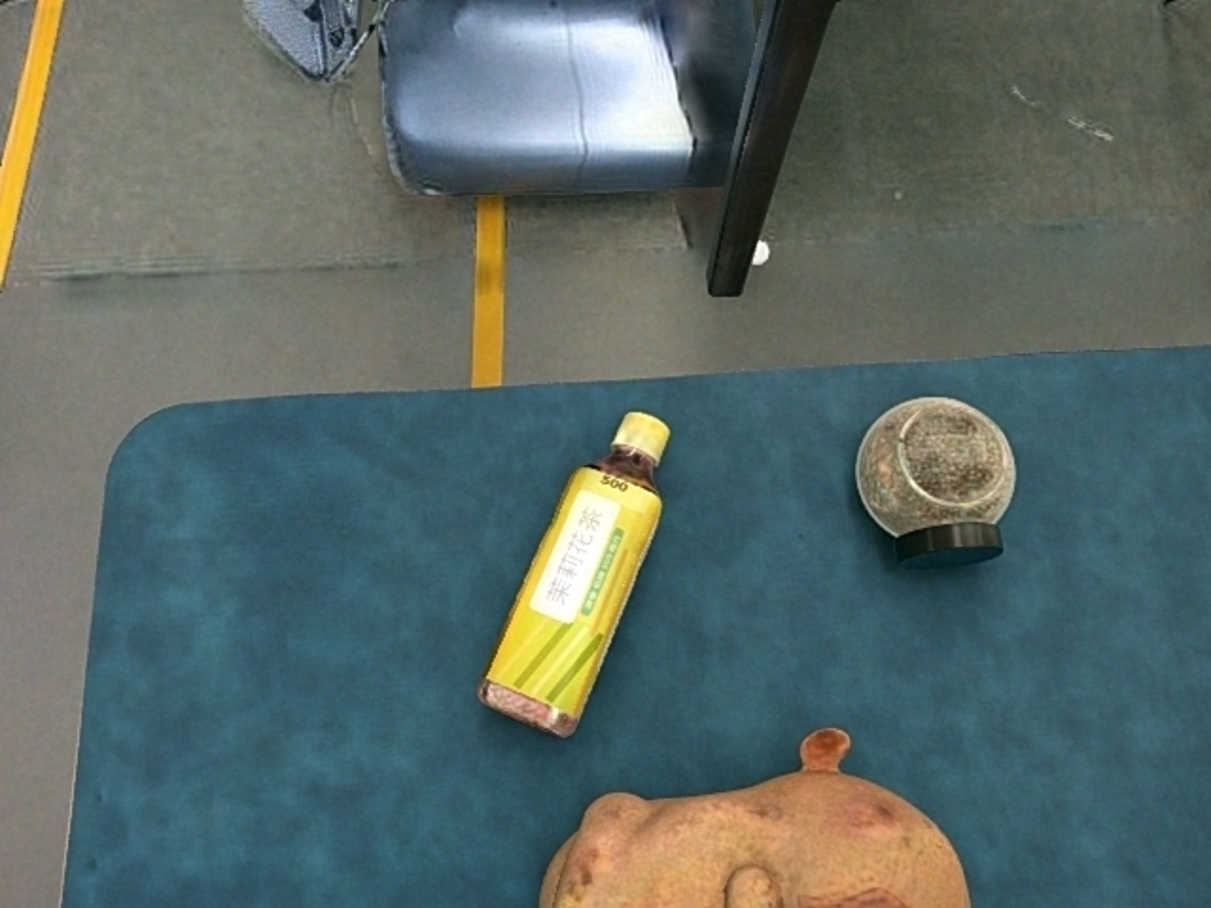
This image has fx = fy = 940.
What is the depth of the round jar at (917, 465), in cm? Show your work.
Real size ≈ 9.4 cm
Endpoints: (855, 474), (1012, 453)
Size in the image = sqrt((1012 - 855)^2 + (474 - 453)^2) = 158 px
Distance = focal length * real size / size in the image = 940 * 9.4 / 158 = 55.9 cm
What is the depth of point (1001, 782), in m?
0.574
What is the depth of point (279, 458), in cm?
63.5
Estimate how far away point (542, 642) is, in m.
0.537
